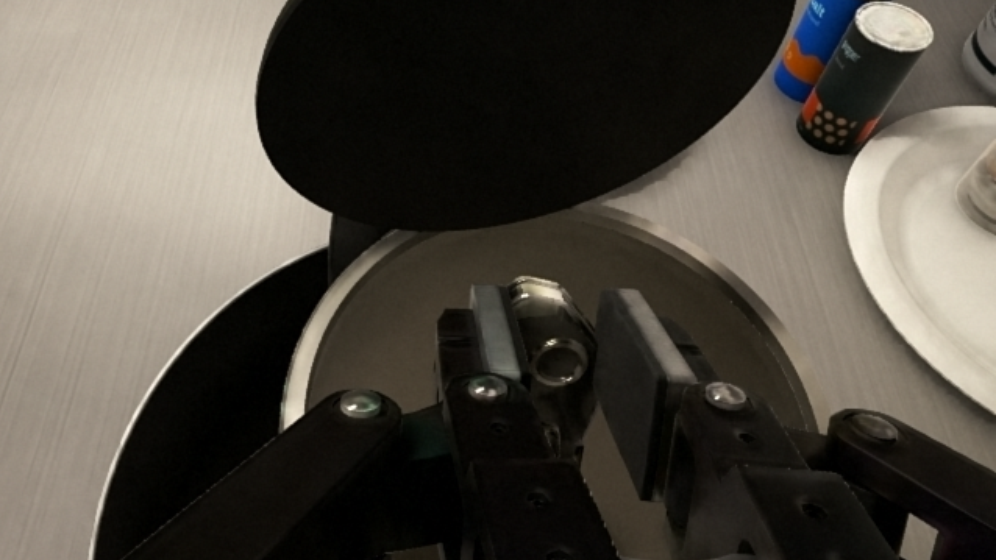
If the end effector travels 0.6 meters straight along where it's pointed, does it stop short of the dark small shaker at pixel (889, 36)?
No
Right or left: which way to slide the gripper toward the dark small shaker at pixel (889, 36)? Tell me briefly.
The dark small shaker at pixel (889, 36) is positioned to the gripper's right.
